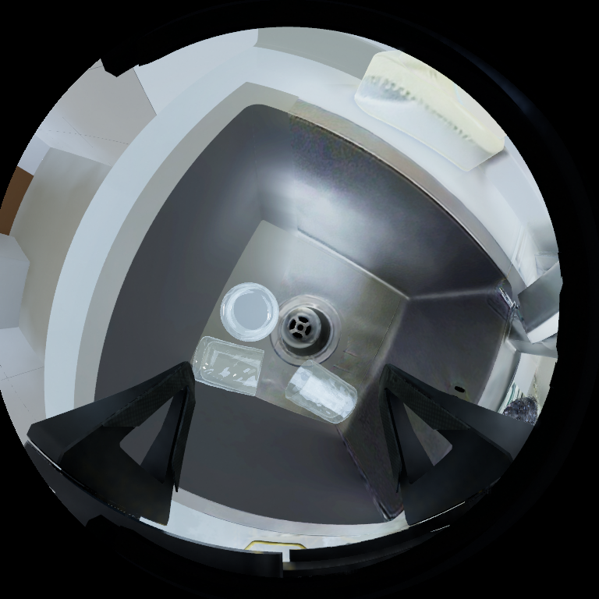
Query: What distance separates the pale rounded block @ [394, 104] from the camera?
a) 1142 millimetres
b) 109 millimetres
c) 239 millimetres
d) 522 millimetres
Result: b) 109 millimetres
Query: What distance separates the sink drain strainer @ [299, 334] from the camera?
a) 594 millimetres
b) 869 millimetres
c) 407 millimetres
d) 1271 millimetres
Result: c) 407 millimetres
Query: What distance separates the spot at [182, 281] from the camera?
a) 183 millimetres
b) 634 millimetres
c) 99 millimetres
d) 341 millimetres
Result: a) 183 millimetres
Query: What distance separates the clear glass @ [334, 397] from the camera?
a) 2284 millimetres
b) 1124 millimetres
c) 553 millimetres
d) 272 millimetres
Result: d) 272 millimetres
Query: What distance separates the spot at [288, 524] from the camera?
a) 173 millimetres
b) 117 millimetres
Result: b) 117 millimetres
